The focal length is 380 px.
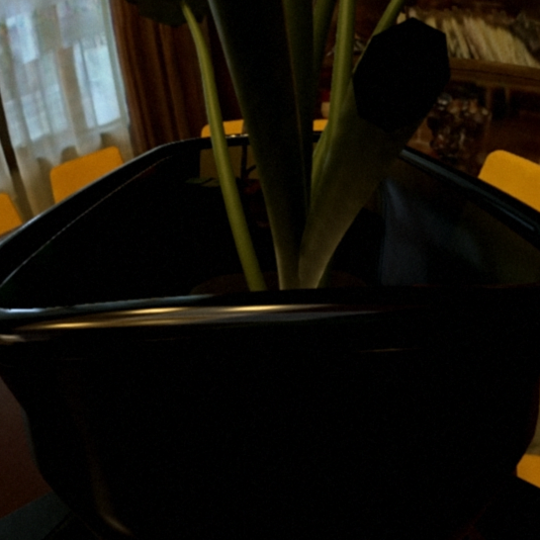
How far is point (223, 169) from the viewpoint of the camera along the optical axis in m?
0.09

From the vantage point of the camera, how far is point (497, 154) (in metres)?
0.71

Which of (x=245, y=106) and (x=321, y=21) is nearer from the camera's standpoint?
(x=245, y=106)

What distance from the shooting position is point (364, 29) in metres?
0.57

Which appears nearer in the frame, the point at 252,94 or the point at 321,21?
the point at 252,94

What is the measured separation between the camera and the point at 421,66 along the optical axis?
0.051 feet

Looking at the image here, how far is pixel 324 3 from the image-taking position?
0.07 m

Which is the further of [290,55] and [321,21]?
[321,21]

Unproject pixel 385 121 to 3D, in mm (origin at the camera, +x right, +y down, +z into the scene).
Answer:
(7, -9, 21)

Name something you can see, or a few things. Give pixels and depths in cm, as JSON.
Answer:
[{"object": "potted plant", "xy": [396, 91], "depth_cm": 1.8}]

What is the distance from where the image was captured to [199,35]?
0.465 feet

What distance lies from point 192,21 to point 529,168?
0.71m

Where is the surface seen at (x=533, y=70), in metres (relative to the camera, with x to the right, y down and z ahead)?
(1.110, -0.947, 1.223)

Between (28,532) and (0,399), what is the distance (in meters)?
0.41

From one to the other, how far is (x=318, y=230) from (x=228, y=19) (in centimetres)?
2.0

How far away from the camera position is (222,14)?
18 mm

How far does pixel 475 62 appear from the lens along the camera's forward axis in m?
1.36

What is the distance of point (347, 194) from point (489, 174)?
888mm
